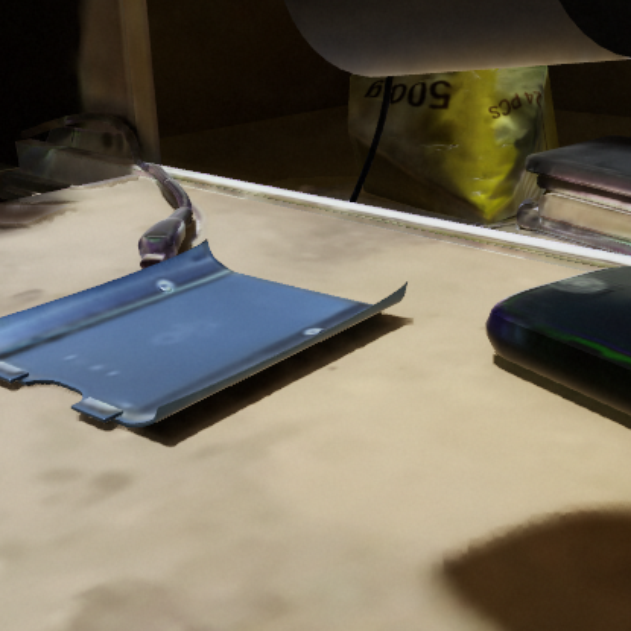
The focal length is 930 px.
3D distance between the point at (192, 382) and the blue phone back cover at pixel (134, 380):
0.4 inches
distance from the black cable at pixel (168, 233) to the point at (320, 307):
2.1 inches
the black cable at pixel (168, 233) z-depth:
9.2 inches
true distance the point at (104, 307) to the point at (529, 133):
17.1 inches
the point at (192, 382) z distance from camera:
6.6 inches
